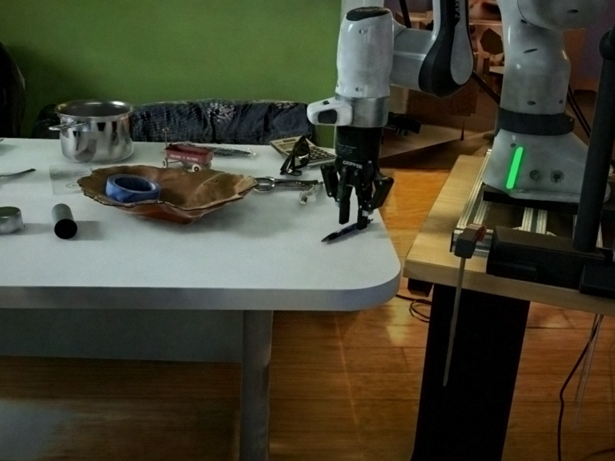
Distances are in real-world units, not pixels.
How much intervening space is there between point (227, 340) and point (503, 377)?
946mm

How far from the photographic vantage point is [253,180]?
50.99 inches

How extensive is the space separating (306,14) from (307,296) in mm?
1360

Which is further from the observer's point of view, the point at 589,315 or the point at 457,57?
the point at 589,315

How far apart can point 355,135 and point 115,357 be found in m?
1.322

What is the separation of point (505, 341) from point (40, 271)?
34.15 inches

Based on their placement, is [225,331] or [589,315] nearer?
[225,331]

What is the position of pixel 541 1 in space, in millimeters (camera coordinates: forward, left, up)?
(1096, -365, 358)

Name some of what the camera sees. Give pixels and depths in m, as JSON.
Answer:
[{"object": "brown irregular bowl", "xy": [205, 191], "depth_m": 1.285}, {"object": "steel pot", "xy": [103, 140], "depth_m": 1.489}, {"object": "red toy wagon", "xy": [182, 149], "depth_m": 1.488}, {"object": "silver cylinder", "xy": [60, 210], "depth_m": 1.159}, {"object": "black sunglasses", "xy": [300, 152], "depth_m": 1.545}]

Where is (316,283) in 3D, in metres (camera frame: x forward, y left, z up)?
(1.030, -0.013, -0.077)

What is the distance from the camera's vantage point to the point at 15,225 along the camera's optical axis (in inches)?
45.15

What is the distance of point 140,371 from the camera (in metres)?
2.076

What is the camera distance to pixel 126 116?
1514 millimetres

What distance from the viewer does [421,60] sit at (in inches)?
42.44

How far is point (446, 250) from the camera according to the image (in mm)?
1132

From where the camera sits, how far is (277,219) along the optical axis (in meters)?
1.254

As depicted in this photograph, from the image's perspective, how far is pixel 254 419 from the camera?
1522 millimetres

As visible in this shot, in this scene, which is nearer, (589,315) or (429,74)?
(429,74)
